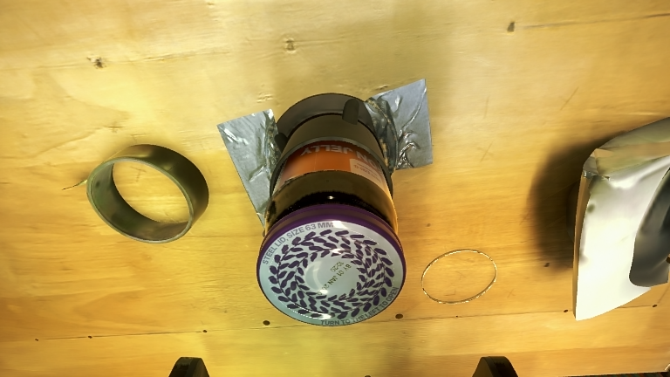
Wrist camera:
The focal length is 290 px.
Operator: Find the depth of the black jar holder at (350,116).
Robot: 204 millimeters
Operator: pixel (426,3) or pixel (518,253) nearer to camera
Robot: Pixel (426,3)
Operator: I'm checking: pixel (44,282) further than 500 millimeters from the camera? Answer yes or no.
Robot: No
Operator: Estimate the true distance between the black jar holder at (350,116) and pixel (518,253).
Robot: 233 millimeters
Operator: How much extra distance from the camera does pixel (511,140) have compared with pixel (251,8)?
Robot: 46 millimeters
